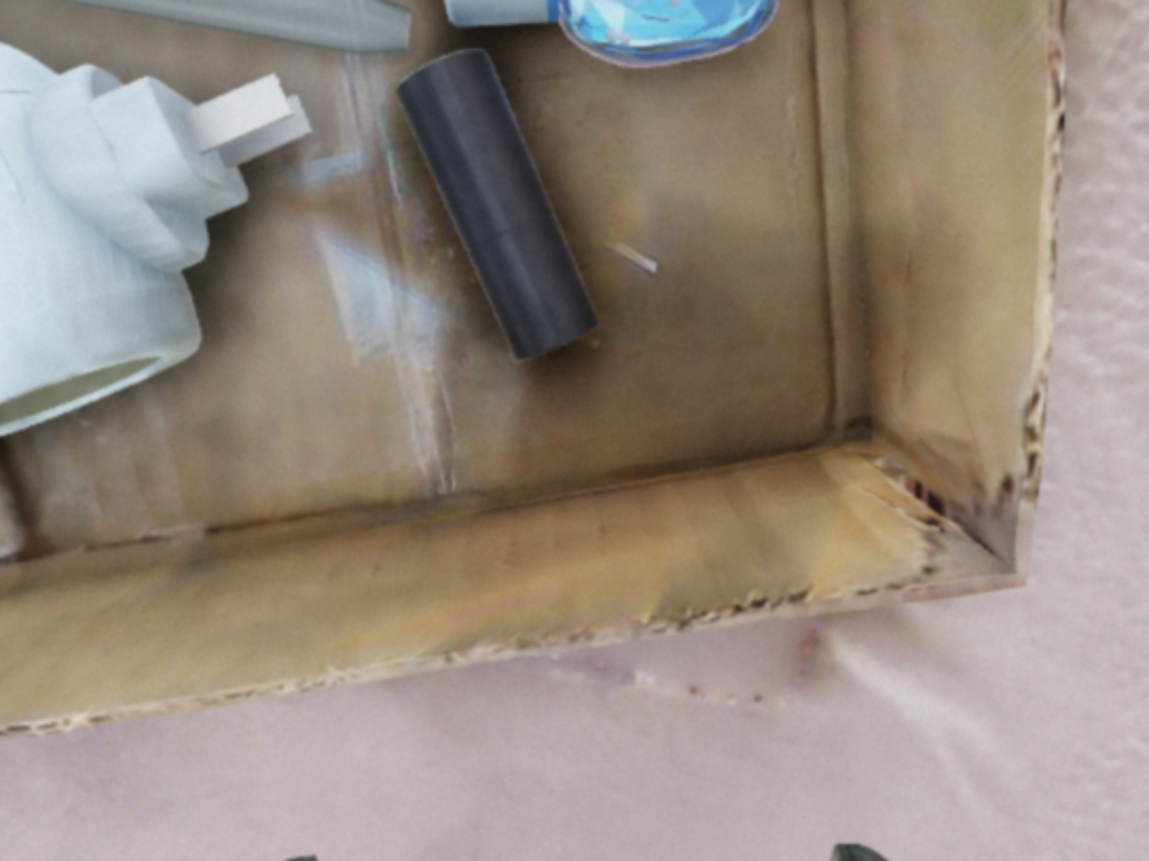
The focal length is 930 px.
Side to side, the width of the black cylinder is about 17 millimeters.
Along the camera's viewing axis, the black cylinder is 161 millimeters out.
